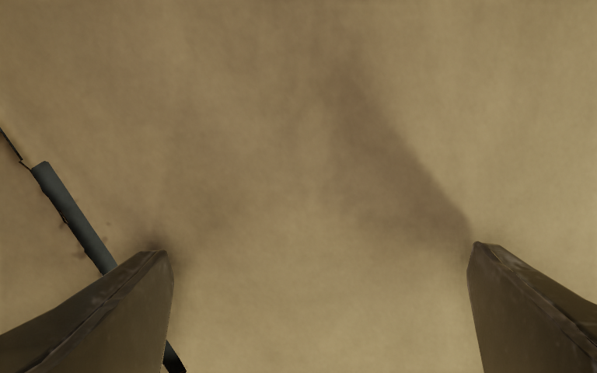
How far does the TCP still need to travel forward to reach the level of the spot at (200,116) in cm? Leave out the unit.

1.8

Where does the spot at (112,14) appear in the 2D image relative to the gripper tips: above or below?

above

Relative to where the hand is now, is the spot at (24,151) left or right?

left

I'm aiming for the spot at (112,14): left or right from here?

left

